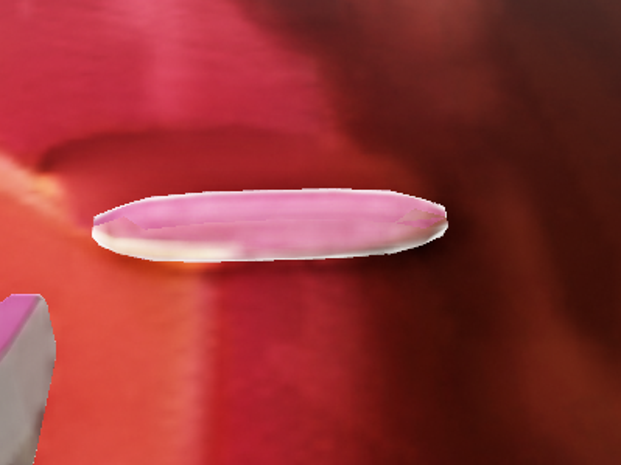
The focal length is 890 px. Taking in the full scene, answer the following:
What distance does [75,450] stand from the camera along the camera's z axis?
178 millimetres

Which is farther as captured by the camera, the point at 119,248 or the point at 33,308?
the point at 119,248

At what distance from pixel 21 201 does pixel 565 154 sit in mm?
134

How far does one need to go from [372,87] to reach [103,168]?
0.07 m

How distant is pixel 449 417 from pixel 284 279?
0.05 metres

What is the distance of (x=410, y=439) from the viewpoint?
7.05 inches

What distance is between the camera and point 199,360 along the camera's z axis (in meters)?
0.19

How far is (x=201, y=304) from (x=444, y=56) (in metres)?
0.10

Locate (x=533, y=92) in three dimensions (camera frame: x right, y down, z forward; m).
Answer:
(0.059, -0.037, 0.234)

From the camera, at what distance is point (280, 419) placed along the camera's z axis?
0.597ft

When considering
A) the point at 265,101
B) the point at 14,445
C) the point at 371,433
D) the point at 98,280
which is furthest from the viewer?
the point at 265,101

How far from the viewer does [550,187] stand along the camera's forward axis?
8.49 inches

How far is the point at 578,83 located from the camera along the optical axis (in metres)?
0.24

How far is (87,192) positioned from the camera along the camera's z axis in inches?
8.50

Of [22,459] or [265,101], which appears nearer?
[22,459]

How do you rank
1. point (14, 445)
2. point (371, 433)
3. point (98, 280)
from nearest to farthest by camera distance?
point (14, 445) < point (371, 433) < point (98, 280)

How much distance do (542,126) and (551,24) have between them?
0.130ft

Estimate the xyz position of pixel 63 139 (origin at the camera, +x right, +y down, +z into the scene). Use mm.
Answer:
(-62, -24, 226)

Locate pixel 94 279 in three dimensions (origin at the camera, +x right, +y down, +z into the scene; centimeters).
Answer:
(-4.9, 1.0, 20.2)

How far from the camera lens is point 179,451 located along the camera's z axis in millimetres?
178

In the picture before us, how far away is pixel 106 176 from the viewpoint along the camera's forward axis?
219 millimetres

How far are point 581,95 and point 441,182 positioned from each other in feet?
0.16

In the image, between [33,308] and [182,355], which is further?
[182,355]
